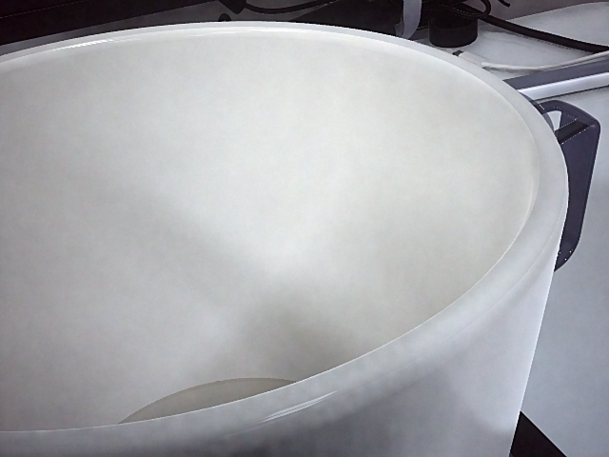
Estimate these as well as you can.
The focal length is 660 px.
| the black cable at (573, 44) depth estimate (cm) | 45.6 |
| depth to the spot at pixel (451, 208) (cm) | 9.1 |
| distance between the black cable at (573, 44) and the spot at pixel (582, 368) (cm) | 28.1 |
| the spot at pixel (27, 142) distance from lens (cm) | 10.0 |
| line length the spot at pixel (451, 208) to the spot at pixel (559, 432) (cm) | 18.0 |
| the spot at pixel (413, 362) depth value (cm) | 4.1 |
| estimated 3D distance, the spot at pixel (27, 142) to the spot at pixel (413, 362) (cm) | 7.9 |
